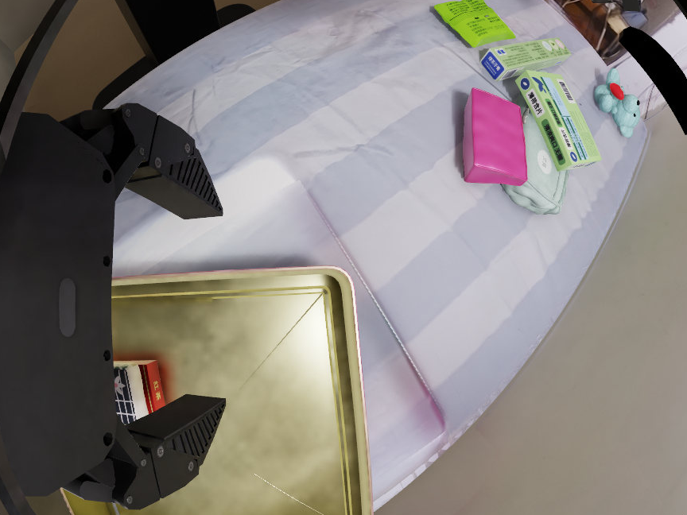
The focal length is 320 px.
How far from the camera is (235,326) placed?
0.27 metres

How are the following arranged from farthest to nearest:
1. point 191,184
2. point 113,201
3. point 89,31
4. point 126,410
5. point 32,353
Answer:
1. point 89,31
2. point 126,410
3. point 191,184
4. point 113,201
5. point 32,353

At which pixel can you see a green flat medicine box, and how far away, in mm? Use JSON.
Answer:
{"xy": [557, 110], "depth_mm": 286}

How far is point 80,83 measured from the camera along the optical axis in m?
0.96

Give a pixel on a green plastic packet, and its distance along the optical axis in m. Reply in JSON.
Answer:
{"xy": [486, 28], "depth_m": 0.330}

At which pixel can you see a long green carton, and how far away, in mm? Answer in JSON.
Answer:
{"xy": [523, 52], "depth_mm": 328}

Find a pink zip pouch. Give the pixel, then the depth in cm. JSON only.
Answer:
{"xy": [502, 147], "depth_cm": 28.0}

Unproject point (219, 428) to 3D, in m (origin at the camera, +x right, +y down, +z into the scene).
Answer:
(-0.116, 0.159, 0.254)

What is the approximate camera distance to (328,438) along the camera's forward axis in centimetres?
26.5

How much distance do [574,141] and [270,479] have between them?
1.580 ft

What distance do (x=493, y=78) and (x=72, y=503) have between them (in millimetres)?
692

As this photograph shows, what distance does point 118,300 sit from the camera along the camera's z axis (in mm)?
258

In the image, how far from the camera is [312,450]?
0.859 ft

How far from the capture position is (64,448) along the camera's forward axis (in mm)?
41

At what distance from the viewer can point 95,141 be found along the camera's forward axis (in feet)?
0.25

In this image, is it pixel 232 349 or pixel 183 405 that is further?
pixel 232 349

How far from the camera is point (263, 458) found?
0.26 metres

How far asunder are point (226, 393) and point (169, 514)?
6.82 inches

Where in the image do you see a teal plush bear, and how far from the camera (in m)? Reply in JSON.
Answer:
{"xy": [625, 108], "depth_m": 0.339}

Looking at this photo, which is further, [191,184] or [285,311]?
[285,311]

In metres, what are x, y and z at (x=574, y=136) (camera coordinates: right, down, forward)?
(0.266, -0.141, 0.285)

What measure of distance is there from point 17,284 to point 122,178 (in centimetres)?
6.1
